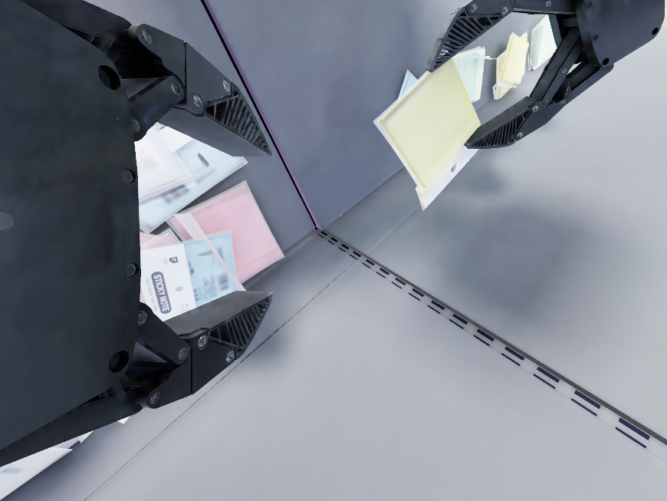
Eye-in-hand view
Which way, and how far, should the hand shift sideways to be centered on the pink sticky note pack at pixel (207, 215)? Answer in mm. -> left by 93 millimeters
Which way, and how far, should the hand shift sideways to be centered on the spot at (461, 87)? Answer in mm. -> right by 160 millimeters
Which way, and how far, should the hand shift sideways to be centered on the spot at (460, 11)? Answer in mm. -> right by 145 millimeters
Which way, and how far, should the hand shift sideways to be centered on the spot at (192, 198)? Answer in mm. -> left by 97 millimeters
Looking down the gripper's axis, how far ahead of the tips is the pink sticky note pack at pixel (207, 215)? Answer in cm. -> ~6.6 centimeters
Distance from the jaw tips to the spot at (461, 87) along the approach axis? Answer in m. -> ~0.095 meters
